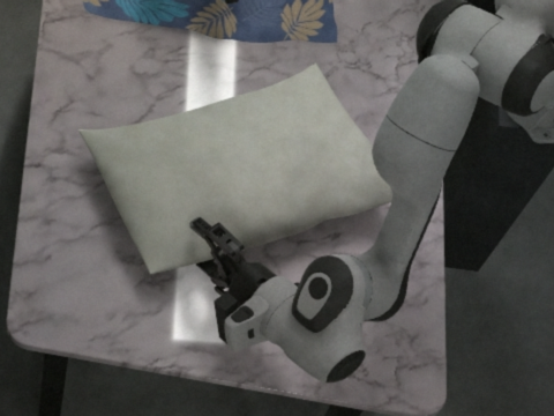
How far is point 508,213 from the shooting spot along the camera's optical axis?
9.507 feet

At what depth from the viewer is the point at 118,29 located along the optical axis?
255.2cm

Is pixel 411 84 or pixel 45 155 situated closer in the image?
pixel 411 84

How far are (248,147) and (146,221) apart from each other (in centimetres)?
20.5

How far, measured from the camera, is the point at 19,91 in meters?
3.307

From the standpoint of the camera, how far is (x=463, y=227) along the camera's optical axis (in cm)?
296.4

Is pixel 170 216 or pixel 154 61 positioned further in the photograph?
pixel 154 61

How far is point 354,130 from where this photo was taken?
96.43 inches

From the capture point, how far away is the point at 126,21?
2562mm

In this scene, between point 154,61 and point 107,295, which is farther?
point 154,61

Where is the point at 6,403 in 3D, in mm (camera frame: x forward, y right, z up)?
(2999, -538, -389)

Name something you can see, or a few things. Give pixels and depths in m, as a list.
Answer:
- white pillow (170,164): 2.350 m

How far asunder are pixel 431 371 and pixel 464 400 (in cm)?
82.0

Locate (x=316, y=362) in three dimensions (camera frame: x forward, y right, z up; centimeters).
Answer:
(214.4, 5.7, -22.0)

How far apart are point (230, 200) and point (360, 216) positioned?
0.253m

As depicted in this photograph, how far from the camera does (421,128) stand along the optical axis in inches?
80.42

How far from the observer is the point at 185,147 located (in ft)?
7.748

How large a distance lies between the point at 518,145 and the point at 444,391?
20.50 inches
